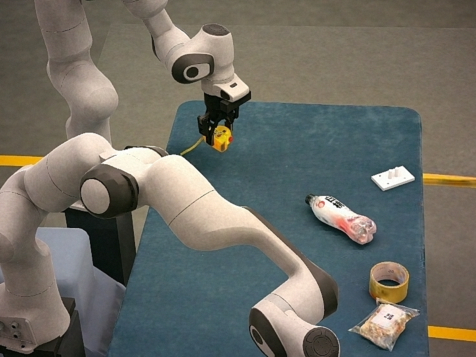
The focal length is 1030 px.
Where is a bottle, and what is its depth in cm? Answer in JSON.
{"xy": [336, 214], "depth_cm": 259.2}
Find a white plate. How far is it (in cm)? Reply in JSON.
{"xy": [398, 173], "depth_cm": 277.6}
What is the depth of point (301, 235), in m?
2.616
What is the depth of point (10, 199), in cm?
211.5
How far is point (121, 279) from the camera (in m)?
2.856
